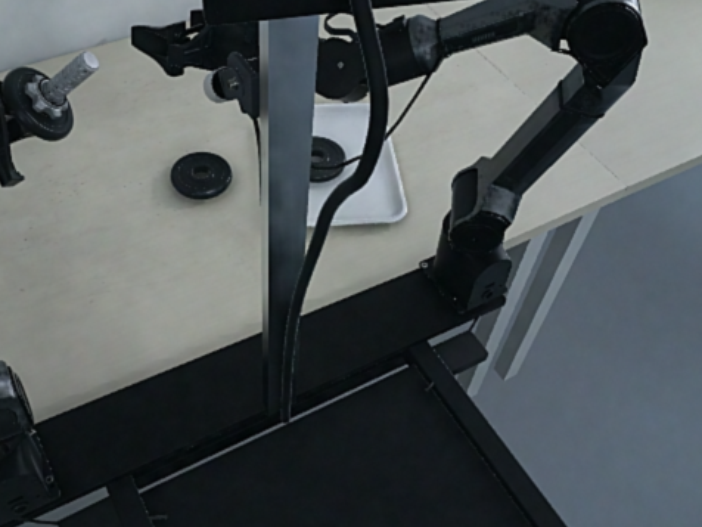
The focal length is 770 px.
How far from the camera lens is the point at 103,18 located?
1.318 metres

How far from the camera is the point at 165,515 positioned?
31.73 inches

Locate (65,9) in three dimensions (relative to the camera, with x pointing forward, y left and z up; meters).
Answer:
(1.270, 0.474, 0.421)

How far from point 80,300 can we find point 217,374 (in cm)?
23.3

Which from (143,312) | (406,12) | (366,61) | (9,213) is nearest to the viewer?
(366,61)

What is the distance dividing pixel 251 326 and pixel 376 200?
0.292 metres

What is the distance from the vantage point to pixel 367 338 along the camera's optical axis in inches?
37.97

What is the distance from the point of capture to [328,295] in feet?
3.417

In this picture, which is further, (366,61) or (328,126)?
(328,126)

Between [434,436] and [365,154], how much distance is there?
0.526 m

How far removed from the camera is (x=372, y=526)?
32.84 inches

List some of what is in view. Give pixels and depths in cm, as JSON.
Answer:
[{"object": "silver collar nut", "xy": [52, 109], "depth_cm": 87.9}, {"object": "black cable", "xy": [373, 154], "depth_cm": 46.6}, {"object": "silver dumbbell bar", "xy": [74, 73], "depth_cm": 84.9}]

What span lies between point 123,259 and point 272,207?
0.498 meters

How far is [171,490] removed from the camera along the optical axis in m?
0.838

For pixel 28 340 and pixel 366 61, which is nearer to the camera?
pixel 366 61

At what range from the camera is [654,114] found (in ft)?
4.418

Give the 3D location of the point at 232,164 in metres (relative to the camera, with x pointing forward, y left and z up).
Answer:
(1.186, 0.184, 0.153)

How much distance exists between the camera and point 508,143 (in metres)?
0.870
